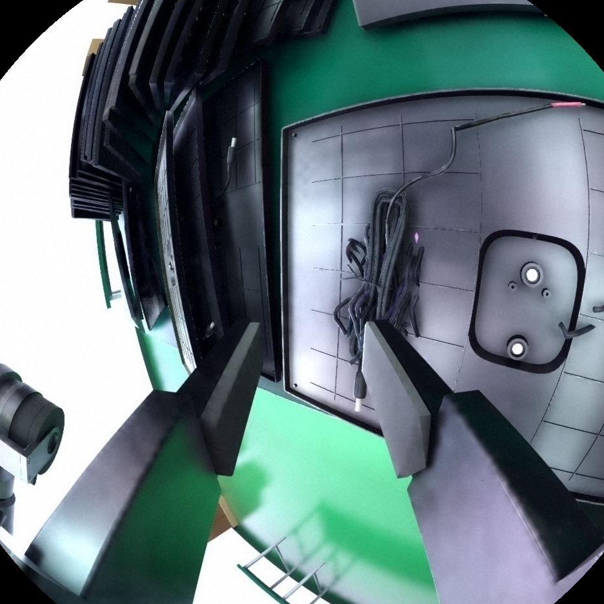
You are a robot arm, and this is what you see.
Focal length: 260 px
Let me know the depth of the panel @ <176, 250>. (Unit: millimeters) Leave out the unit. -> 260
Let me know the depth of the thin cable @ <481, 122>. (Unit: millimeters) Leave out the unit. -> 93
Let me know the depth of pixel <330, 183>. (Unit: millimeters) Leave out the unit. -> 184
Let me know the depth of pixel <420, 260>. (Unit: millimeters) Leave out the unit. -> 149
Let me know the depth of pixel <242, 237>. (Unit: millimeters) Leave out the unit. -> 286
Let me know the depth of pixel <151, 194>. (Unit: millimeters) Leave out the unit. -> 511
